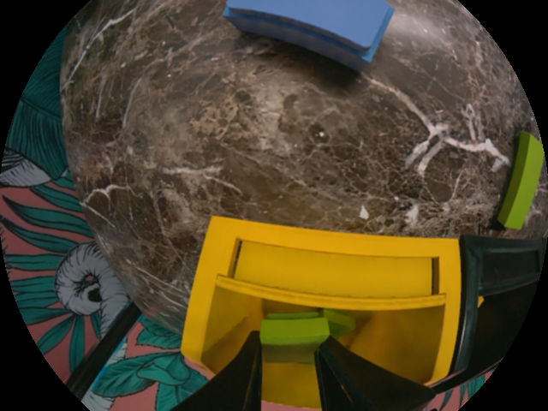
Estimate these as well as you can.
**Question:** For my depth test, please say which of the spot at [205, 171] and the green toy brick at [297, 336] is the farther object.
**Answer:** the spot at [205, 171]

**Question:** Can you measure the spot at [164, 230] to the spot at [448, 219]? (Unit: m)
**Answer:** 0.208 metres

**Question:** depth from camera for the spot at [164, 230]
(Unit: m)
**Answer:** 0.141 metres

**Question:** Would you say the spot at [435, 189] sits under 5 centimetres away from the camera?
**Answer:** no

